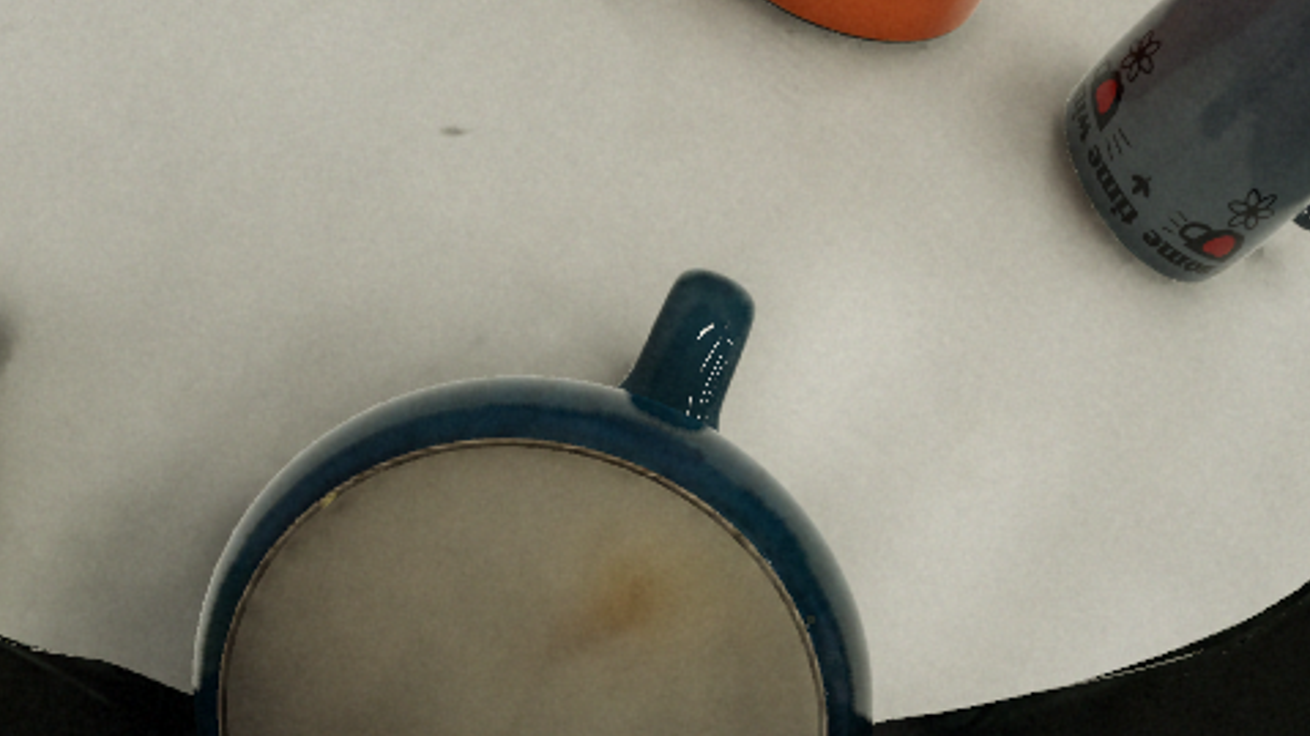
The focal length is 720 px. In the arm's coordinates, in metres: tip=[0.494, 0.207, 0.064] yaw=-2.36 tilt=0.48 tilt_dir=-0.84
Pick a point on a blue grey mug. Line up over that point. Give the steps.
Blue grey mug: at (1300, 25)
Spot straight below the gripper: (560, 685)
Gap right in the picture ≈ 0.146 m
Gap up in the picture ≈ 0.107 m
Picture right, in the arm's axes = (cos(yaw), sin(yaw)) = (cos(-2.36), sin(-2.36)) = (-0.710, -0.704)
Picture up, in the arm's axes = (-sin(yaw), cos(yaw)) = (0.704, -0.710)
Move = gap right * picture right + gap up * picture up = 0.146 * (-0.710, -0.704) + 0.107 * (0.704, -0.710) = (-0.028, -0.179) m
Goal = tip + move = (0.494, 0.207) + (-0.028, -0.179) = (0.466, 0.028) m
Length of the move = sqrt((-0.028)^2 + (-0.179)^2) = 0.181 m
Lined up before the move (within 0.02 m)? 0.181 >= 0.02, so no
